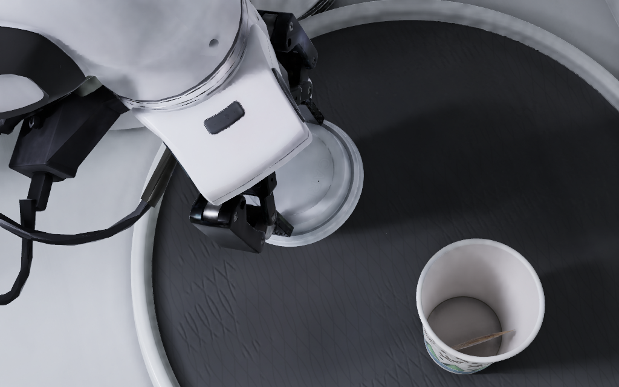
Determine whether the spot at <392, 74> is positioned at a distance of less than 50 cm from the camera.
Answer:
Nope
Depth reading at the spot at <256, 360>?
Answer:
103.2 cm
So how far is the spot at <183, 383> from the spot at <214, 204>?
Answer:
36.5 cm
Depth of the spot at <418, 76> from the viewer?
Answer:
111.0 cm
